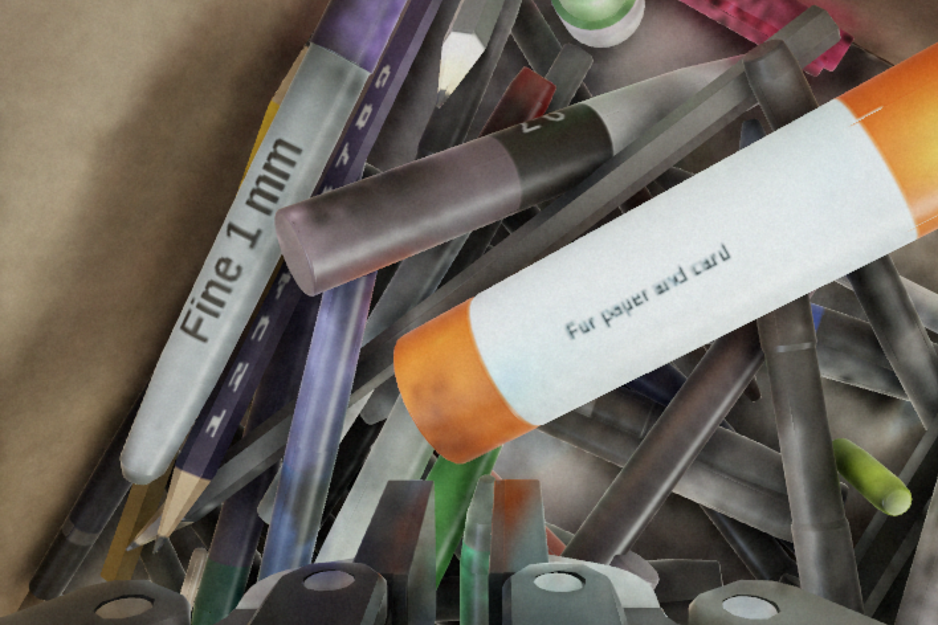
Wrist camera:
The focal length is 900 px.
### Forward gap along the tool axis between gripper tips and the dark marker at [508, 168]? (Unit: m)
Approx. 0.010 m.

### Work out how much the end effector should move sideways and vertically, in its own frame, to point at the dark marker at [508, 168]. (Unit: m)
The gripper should go 0.007 m right and 0.058 m up.

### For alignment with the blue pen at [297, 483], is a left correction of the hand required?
yes

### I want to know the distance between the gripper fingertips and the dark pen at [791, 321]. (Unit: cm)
roughly 6.3 cm

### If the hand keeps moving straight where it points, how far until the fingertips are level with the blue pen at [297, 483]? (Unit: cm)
Looks like 2.0 cm.

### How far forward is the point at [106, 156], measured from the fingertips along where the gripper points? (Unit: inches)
Around 0.6 in to go.

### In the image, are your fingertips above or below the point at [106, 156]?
The fingertips appear below the point at [106, 156] in the image.

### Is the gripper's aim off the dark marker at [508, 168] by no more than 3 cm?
no

